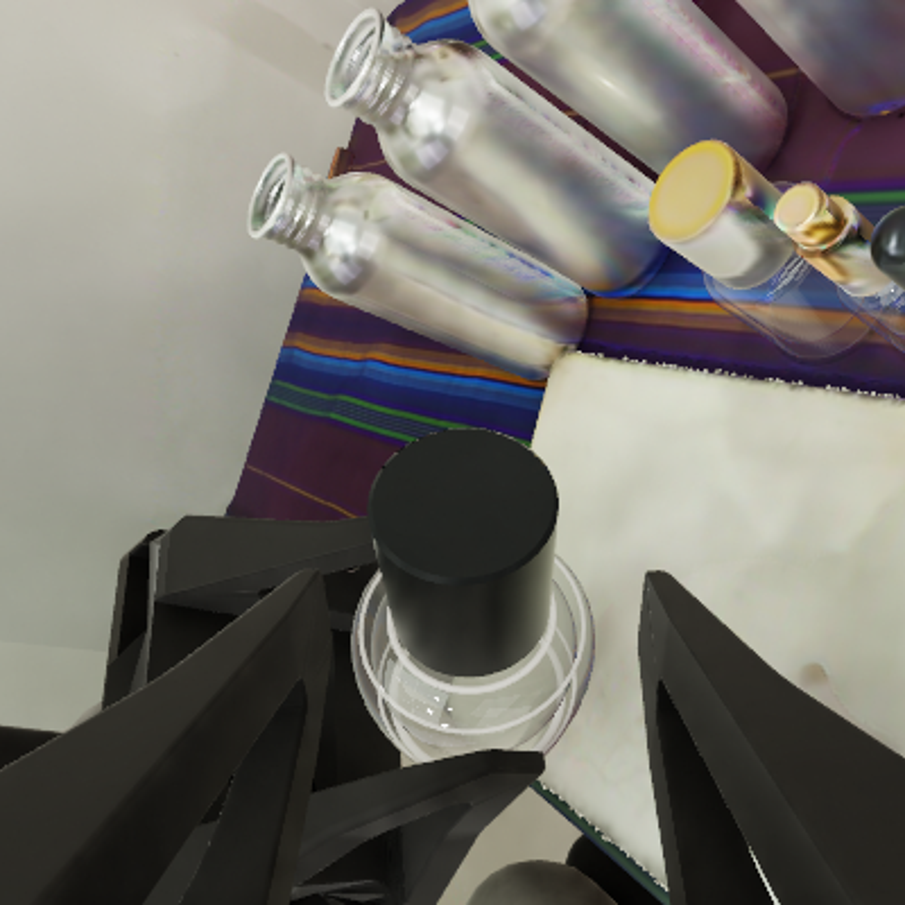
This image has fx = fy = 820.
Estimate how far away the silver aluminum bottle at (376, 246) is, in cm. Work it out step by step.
Physical size: about 15.5 cm
Edges: (255, 186), (576, 346)
Apparent size = sqrt((576 - 255)^2 + (346 - 186)^2) = 359 px
Distance = focal length * physical size / apparent size = 820 * 15.5 / 359 = 35.4 cm
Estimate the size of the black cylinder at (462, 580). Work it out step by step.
Physical size: about 4.0 cm
Edges: (462, 428), (462, 676)
Apparent size = 676 - 428 = 248 px
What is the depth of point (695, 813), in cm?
9.6
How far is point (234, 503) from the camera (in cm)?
66.3
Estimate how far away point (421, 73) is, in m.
0.29
